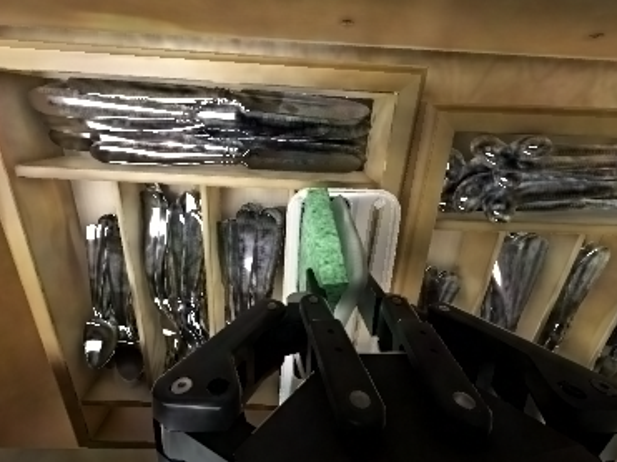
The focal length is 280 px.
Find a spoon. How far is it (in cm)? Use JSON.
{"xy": [97, 339], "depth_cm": 27.4}
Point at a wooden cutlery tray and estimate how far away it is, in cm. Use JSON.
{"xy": [44, 218], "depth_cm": 22.3}
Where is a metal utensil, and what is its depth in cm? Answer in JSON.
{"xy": [531, 191], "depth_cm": 20.5}
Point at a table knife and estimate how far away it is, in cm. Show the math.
Position in the image: (220, 112)
Endpoints: (26, 99), (330, 127)
Apparent size = sqrt((330 - 26)^2 + (127 - 99)^2) = 305 px
Actual size: about 22.2 cm
Distance from the camera = focal length * actual size / apparent size = 280 * 22.2 / 305 = 20.4 cm
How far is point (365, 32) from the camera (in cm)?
18.8
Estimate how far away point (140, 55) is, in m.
0.167
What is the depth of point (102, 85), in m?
0.196
